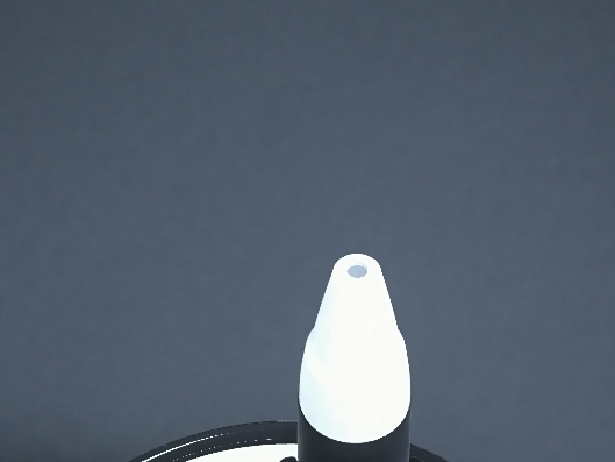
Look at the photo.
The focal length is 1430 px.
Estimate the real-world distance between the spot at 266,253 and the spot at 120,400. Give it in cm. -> 4.3 cm.
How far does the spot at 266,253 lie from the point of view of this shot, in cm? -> 30.1 cm.
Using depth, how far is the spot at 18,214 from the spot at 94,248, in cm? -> 1.8 cm.
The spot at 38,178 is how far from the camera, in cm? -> 30.2 cm.
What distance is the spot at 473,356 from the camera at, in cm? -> 29.8 cm.
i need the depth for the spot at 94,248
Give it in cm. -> 29.9 cm.
